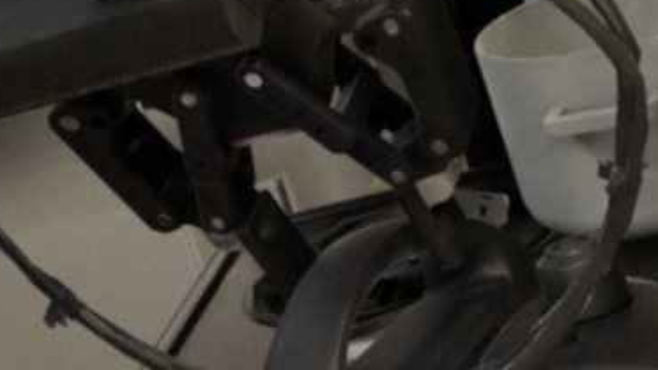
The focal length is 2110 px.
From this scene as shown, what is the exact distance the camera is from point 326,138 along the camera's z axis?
66.9 centimetres

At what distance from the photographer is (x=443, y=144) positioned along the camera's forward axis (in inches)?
26.16

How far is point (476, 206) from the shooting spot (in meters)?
1.516

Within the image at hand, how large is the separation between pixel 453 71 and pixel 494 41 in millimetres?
816

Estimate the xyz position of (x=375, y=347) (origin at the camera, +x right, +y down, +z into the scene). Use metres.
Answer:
(0.017, 0.057, 0.743)

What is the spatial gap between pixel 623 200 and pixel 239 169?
0.196 metres

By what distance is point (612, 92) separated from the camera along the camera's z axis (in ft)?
4.313

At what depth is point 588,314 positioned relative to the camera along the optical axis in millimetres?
696

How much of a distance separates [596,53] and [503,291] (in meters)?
0.561

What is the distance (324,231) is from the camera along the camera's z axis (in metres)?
1.617

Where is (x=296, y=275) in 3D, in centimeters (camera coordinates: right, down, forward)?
(-1.1, 3.1, 73.2)

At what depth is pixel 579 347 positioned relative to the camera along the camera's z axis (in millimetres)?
677

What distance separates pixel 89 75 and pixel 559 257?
200mm

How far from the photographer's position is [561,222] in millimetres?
1387

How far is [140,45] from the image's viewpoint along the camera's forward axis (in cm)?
55.5

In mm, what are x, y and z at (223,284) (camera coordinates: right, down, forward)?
(-78, 73, 1569)
